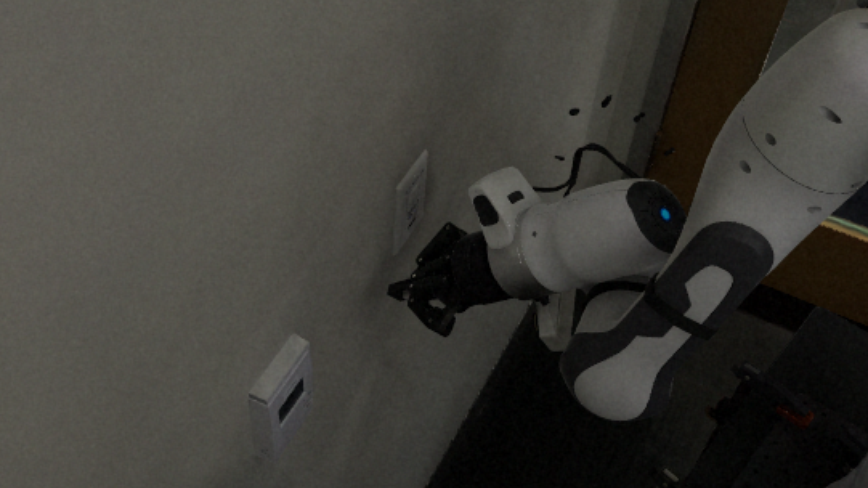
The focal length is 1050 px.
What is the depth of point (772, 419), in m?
1.30
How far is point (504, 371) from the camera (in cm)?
236.3
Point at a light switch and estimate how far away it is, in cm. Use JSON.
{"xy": [416, 190], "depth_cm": 122.7}
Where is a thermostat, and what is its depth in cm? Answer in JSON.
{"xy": [270, 419], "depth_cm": 102.1}
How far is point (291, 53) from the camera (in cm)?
81.6
